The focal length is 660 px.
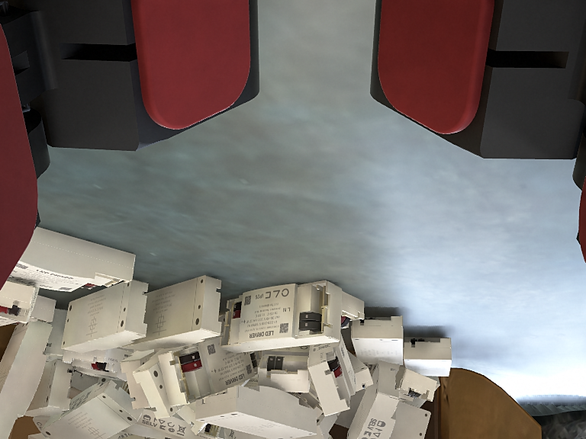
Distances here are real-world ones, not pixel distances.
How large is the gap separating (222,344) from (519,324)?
0.225m

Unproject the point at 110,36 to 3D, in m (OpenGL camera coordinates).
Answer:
(-0.032, 0.032, -0.115)

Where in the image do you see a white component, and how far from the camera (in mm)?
[334,363], 442 mm

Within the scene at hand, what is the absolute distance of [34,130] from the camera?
0.386 ft

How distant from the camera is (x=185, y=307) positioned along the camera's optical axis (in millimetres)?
437

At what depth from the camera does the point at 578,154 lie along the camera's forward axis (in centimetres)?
11.8

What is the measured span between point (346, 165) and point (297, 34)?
0.087 meters

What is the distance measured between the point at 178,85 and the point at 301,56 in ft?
0.328

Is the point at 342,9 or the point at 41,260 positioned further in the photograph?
the point at 41,260

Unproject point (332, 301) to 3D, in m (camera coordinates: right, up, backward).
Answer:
(0.025, -0.053, -0.427)

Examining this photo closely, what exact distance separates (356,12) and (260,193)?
133 millimetres

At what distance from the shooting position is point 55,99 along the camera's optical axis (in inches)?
4.82

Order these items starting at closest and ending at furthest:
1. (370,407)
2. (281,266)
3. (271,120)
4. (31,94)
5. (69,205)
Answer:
(31,94)
(271,120)
(69,205)
(281,266)
(370,407)

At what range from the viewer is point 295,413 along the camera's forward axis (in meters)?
0.469

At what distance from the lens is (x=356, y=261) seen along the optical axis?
395 millimetres

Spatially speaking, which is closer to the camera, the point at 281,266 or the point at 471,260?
the point at 471,260

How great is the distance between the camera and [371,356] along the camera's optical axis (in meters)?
0.523

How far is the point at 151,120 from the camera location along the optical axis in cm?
12.6
